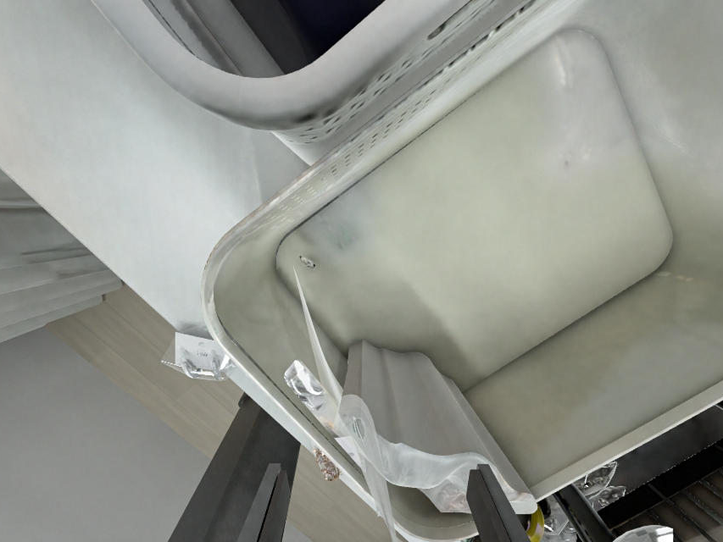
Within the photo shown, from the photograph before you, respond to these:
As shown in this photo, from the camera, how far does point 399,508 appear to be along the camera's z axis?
0.638ft

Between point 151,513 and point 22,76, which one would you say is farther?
point 151,513

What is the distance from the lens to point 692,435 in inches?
12.85

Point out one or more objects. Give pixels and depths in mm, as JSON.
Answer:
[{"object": "black plastic basket", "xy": [710, 460], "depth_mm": 244}, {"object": "plastic bag", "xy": [427, 422], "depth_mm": 179}]

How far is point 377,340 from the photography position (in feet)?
0.875

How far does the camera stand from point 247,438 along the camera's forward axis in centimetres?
53.1

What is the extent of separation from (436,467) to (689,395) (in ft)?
0.634

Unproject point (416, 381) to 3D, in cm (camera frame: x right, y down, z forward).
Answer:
(4.8, 9.8, 22.4)

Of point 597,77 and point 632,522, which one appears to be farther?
point 632,522

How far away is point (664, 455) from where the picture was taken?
0.332 meters

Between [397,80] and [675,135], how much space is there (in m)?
0.261

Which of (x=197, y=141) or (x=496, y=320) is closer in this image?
(x=197, y=141)

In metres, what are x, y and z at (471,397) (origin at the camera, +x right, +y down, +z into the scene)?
(0.120, 0.138, 0.277)

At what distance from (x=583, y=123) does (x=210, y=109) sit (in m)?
0.303

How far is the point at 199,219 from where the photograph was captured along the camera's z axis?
9.11 inches

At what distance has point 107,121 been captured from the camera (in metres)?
0.209

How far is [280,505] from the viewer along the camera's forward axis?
8.3 centimetres

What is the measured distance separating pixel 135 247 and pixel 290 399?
20.6 cm
